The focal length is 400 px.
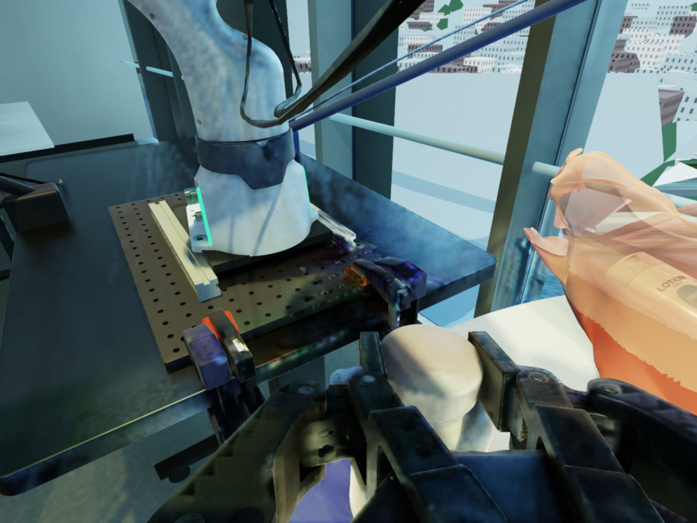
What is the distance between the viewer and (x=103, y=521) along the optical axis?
1.199 metres

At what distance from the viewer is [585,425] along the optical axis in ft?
0.299

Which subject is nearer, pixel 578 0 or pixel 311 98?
pixel 311 98

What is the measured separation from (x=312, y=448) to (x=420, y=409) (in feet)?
0.143

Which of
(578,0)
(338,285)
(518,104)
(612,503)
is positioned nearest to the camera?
(612,503)

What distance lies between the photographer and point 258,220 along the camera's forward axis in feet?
1.626

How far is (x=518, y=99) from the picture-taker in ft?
3.474

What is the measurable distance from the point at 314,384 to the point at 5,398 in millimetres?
419

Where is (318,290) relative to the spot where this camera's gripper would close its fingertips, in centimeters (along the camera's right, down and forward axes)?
(-6.7, -0.3, 33.2)

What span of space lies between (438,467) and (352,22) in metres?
1.924

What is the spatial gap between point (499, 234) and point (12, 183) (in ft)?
3.851

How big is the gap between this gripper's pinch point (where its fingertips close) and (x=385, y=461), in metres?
0.076

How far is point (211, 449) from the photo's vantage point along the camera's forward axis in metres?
1.291

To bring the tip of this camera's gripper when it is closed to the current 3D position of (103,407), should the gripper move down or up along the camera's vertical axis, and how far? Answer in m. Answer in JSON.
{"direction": "down", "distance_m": 0.096}

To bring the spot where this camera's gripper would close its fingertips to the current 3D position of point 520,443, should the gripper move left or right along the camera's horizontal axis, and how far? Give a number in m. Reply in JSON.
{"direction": "right", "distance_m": 0.022}

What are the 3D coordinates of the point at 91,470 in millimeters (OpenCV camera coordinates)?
(-854, 697, 1334)

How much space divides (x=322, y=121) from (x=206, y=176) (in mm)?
1416

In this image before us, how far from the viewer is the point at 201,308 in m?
0.470

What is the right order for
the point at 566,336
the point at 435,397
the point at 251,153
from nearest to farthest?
the point at 435,397
the point at 566,336
the point at 251,153

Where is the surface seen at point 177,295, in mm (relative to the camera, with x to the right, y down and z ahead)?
(-211, 41, 493)

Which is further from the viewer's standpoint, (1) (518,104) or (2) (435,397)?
(1) (518,104)

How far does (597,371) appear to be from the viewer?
297 millimetres

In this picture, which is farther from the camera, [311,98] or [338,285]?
[338,285]

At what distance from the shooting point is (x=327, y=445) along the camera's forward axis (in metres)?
0.112

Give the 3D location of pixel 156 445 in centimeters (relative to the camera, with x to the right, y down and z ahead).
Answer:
(-67.6, 64.7, 141.1)

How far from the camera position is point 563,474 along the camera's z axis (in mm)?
77

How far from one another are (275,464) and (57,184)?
0.917m
